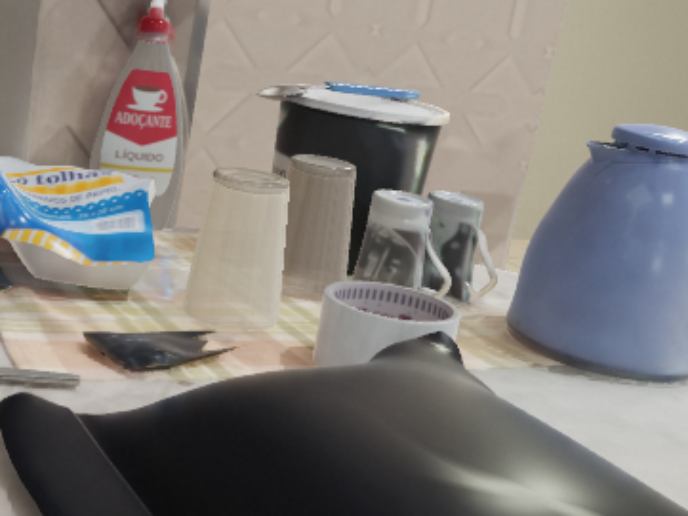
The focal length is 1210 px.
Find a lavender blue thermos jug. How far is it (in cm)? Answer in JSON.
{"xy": [607, 277], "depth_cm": 84.0}
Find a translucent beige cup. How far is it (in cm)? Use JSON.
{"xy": [223, 252], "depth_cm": 81.8}
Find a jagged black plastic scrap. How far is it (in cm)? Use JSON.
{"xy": [168, 357], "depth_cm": 73.2}
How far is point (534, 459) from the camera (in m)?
0.503
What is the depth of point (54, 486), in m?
0.535
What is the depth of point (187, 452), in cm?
53.4
